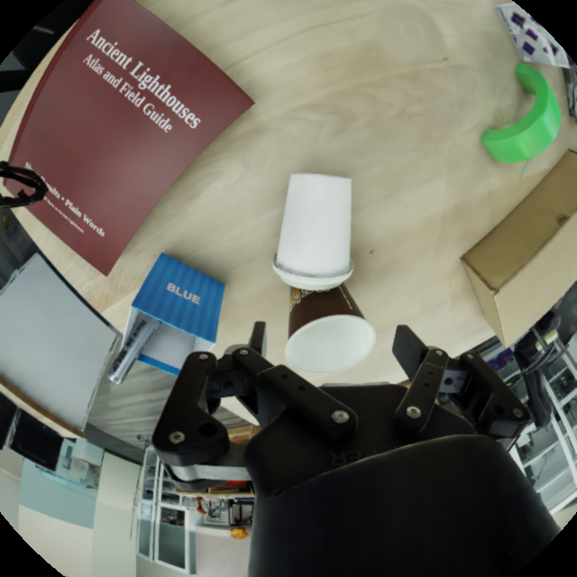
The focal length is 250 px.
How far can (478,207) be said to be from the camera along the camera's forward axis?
0.849ft

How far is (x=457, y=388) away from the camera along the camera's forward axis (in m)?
0.107

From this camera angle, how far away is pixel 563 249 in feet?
0.674

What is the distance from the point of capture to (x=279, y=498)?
0.131ft

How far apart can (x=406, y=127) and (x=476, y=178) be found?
0.123m

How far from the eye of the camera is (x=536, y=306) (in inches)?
10.93

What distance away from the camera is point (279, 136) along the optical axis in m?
0.204

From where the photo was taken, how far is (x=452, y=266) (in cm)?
31.9

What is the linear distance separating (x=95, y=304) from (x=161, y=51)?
1.137ft

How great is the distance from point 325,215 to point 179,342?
0.242m

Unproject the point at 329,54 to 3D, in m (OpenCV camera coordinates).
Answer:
(0.037, -0.209, 0.154)

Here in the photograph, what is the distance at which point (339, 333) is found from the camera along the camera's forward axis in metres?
0.286

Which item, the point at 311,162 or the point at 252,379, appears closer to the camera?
the point at 252,379

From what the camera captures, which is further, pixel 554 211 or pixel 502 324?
pixel 502 324

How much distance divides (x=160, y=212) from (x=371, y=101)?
0.800 ft

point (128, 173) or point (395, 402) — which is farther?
point (128, 173)

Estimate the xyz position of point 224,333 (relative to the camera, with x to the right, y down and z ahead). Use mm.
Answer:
(-96, 67, 363)
